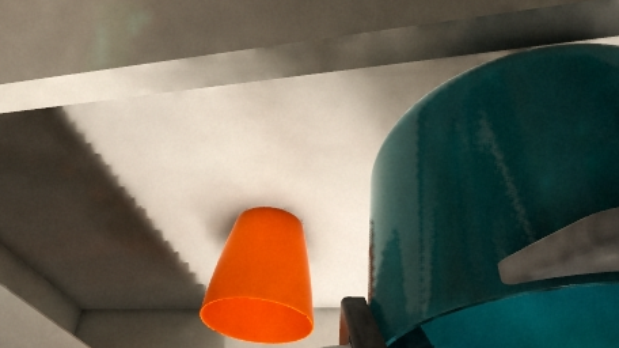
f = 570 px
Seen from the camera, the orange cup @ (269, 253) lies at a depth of 15in.
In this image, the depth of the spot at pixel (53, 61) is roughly 8in.
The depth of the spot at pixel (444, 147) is 6in.
